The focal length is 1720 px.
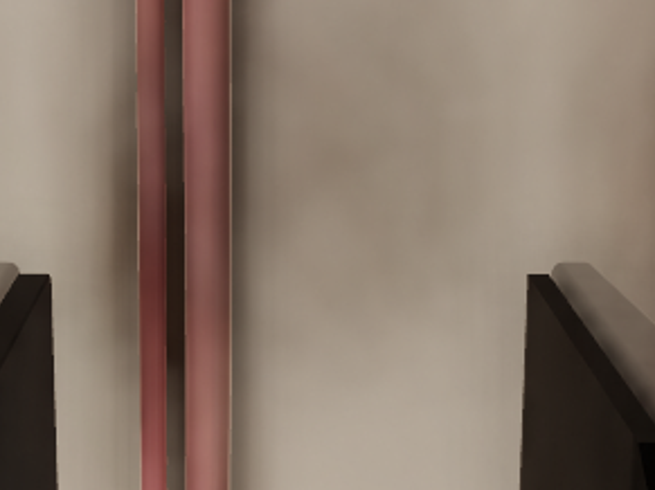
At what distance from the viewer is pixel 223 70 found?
0.559ft

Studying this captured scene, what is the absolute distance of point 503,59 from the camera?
178mm

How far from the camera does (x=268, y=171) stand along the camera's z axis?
0.590ft

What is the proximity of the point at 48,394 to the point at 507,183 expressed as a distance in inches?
2.13

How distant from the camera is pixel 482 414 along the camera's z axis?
18.9cm

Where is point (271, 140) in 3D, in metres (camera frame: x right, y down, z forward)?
(-0.006, -0.011, 0.179)

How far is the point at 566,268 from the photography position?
162 millimetres

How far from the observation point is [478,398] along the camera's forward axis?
0.619 feet

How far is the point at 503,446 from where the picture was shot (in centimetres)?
19.0

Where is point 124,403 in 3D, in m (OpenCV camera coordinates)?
(-0.022, 0.017, 0.186)

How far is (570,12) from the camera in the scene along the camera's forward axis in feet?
0.58

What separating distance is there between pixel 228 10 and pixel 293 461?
5.1 centimetres

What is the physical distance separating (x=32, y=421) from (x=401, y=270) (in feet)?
0.16

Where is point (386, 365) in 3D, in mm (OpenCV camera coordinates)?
(6, 13, 187)

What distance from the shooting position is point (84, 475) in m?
0.19

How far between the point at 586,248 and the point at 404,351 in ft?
0.07

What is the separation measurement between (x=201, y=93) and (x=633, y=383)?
2.37 inches
